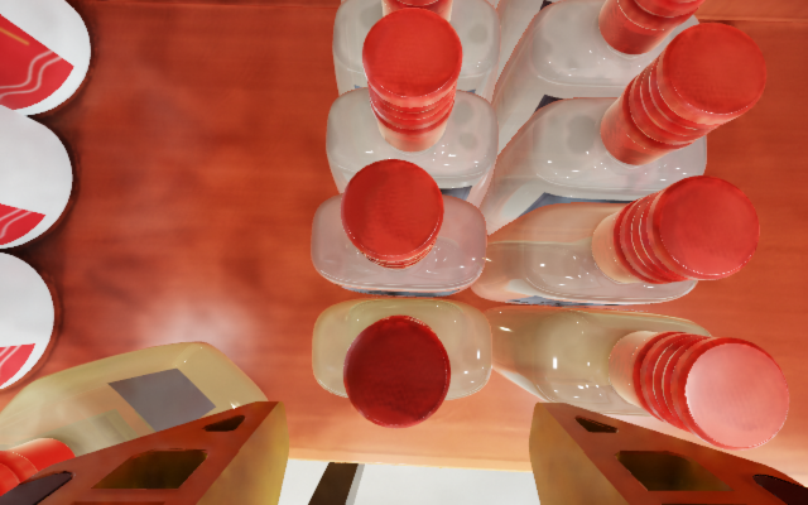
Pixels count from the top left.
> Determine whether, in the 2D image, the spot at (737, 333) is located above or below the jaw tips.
above
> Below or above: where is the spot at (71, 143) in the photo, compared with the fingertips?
above
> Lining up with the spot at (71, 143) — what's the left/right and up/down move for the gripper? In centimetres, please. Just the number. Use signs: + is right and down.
-19.6, -1.6
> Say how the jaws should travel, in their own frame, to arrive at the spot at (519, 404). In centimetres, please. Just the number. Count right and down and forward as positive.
6.1, 10.8, 11.8
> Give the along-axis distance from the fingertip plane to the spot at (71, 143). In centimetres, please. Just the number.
19.9
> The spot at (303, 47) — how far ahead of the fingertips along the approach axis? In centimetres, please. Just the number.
22.7
